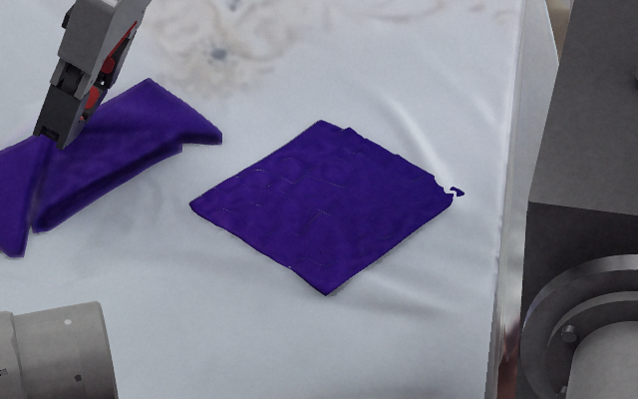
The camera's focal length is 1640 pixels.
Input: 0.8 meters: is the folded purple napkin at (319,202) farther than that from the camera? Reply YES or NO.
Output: YES
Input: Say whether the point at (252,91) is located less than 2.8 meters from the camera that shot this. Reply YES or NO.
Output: YES
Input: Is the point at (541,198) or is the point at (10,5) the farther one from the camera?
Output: the point at (10,5)
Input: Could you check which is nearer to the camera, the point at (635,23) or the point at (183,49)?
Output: the point at (635,23)
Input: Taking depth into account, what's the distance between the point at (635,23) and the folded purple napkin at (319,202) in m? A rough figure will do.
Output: roughly 0.8 meters
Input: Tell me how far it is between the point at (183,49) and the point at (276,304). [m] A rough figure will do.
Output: roughly 0.5 meters
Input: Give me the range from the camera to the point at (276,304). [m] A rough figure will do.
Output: roughly 1.9 meters
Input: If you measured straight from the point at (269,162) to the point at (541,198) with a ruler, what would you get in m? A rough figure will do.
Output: roughly 1.0 meters
